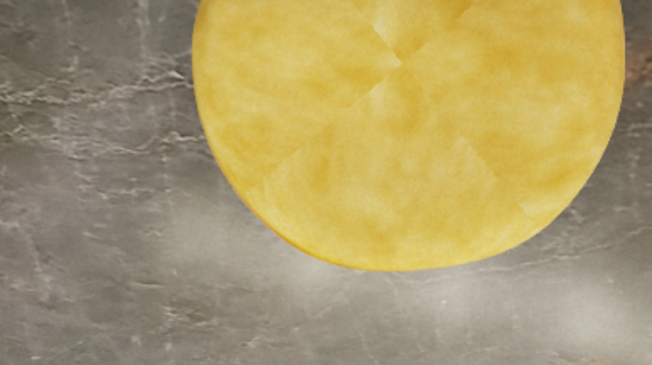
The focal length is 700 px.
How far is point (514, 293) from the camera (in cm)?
21.9
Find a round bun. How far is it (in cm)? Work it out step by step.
Location: (352, 69)
Opposite edges: (195, 22), (609, 140)
Size in the image = √((609 − 195)² + (140 − 22)²) = 430 px
True size ≈ 9.1 cm
Distance from the camera = focal length × true size / size in the image = 700 × 9.1 / 430 = 14.8 cm
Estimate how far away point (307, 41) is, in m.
0.149
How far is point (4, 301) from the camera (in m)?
0.256
